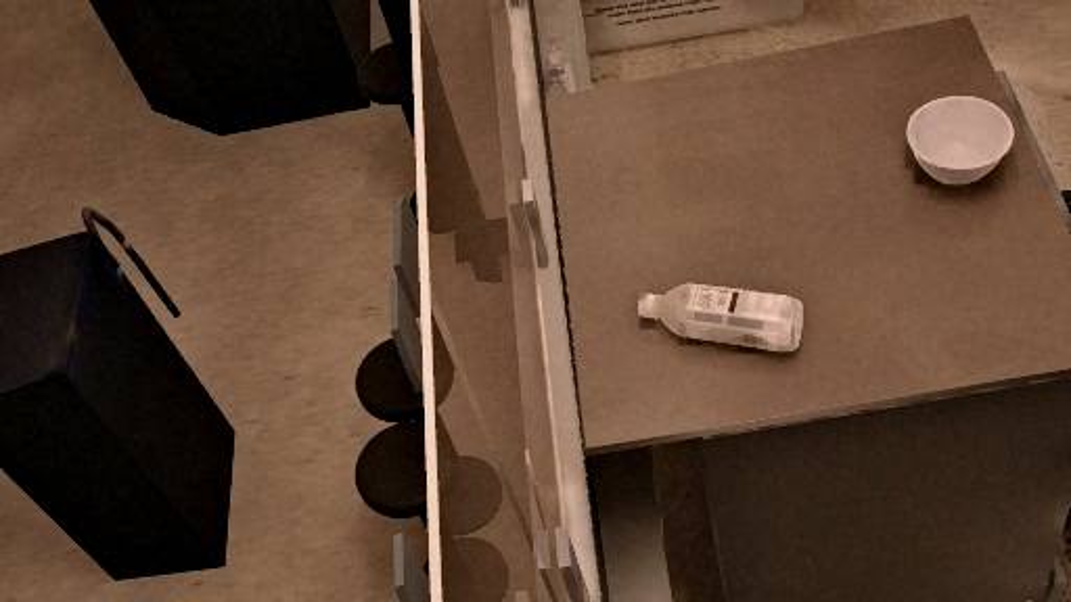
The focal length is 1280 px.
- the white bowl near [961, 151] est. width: 13 centimetres
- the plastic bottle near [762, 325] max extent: 21 centimetres
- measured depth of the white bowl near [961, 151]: 172 centimetres
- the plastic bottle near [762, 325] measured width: 7 centimetres
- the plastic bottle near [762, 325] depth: 155 centimetres
